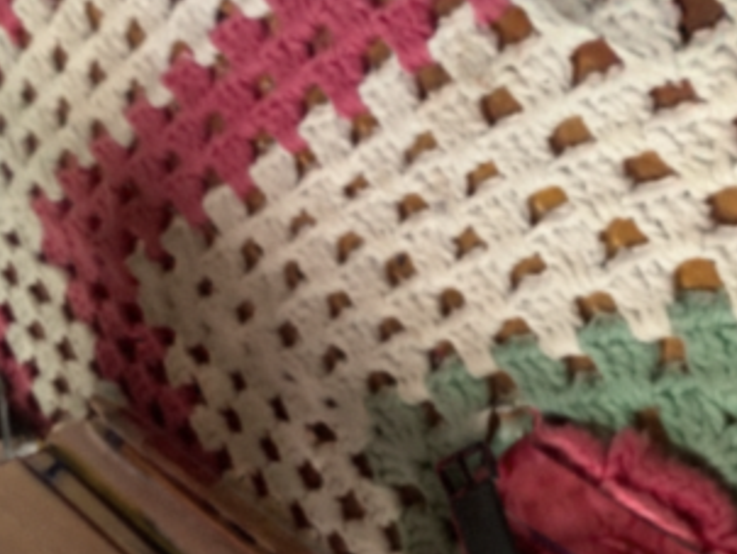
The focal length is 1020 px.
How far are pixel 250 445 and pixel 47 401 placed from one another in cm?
14.0

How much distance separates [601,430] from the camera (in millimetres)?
254

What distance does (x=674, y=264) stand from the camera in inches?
9.09

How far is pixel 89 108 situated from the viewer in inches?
14.67

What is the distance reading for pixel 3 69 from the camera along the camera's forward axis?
406 millimetres

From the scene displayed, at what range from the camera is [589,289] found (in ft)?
0.811

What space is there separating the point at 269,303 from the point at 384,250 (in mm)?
55

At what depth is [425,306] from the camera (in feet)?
0.946

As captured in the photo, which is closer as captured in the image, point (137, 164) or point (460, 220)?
point (460, 220)

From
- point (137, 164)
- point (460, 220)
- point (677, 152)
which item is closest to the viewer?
point (677, 152)

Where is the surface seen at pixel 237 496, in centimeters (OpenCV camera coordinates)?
(-4.7, 8.0, 37.1)

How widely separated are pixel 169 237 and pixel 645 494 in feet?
0.633

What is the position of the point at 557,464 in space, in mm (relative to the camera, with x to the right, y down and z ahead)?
(49, 48, 257)

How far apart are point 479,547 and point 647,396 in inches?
2.71

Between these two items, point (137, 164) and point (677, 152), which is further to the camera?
point (137, 164)

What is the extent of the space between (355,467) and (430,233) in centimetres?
8.9

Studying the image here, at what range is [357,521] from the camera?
0.336m

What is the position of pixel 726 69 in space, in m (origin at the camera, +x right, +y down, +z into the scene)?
(0.074, -0.043, 0.212)

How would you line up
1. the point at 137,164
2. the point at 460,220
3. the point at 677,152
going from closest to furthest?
the point at 677,152 → the point at 460,220 → the point at 137,164

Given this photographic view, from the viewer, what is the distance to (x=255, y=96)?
1.029ft

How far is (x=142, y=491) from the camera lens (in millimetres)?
402

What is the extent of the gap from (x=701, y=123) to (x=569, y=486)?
3.75 inches

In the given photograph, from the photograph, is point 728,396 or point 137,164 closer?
point 728,396
